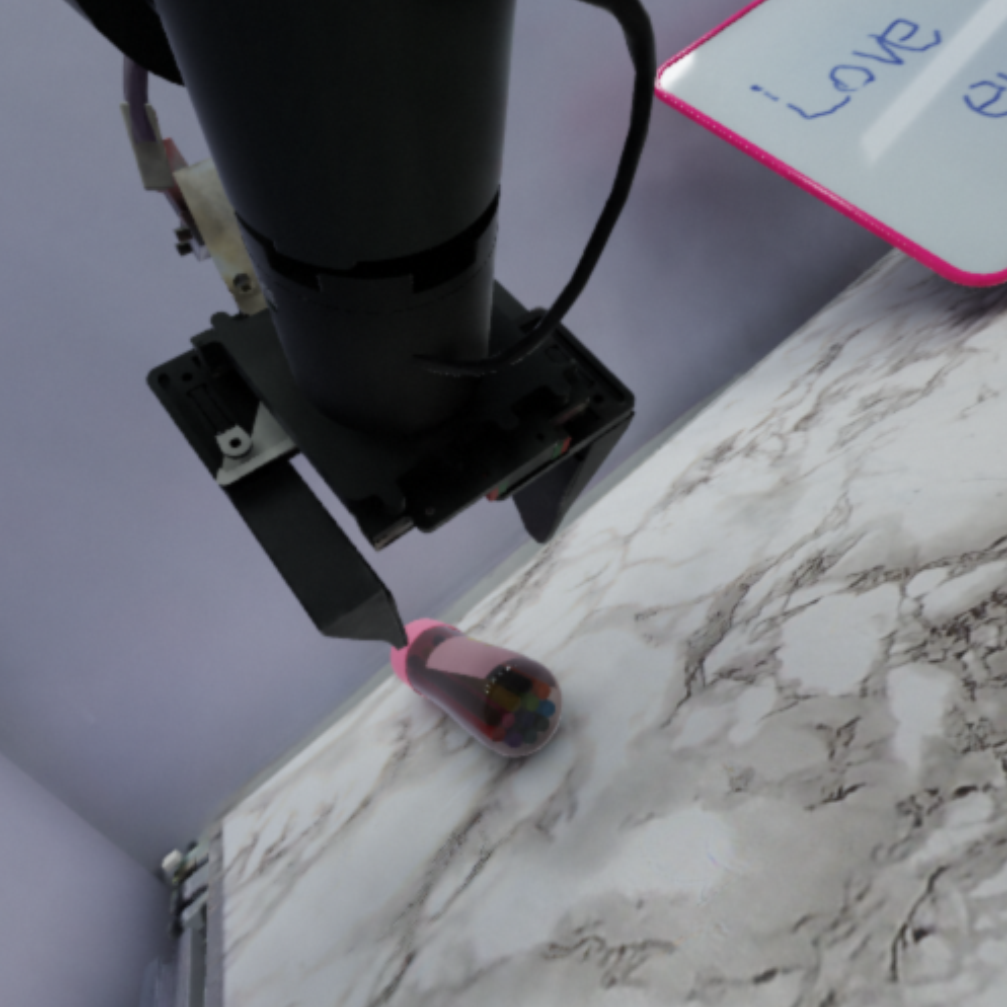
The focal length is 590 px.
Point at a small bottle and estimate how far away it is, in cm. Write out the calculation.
Pixel: (509, 710)
Edges: (464, 727), (503, 648)
Apparent span = √((503 - 464)² + (727 - 648)²) = 88 px
True span ≈ 3.9 cm
Depth = focal length · true span / apparent span = 590 · 3.9 / 88 = 26.1 cm
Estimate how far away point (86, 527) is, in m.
0.367
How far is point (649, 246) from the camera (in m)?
0.519
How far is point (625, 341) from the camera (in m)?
0.517
